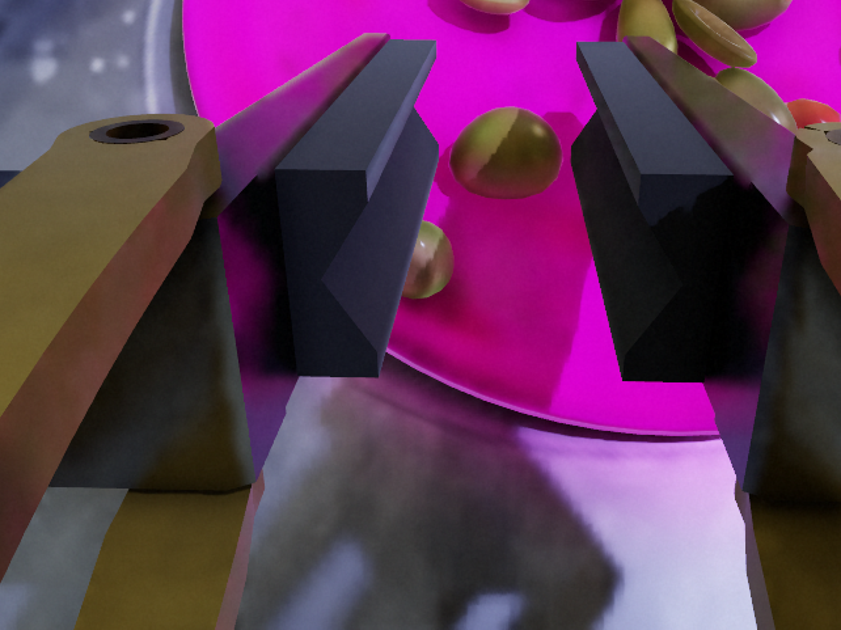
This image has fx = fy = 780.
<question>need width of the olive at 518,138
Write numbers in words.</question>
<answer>Two centimetres.</answer>
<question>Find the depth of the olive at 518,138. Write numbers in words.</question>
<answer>Thirteen centimetres.</answer>
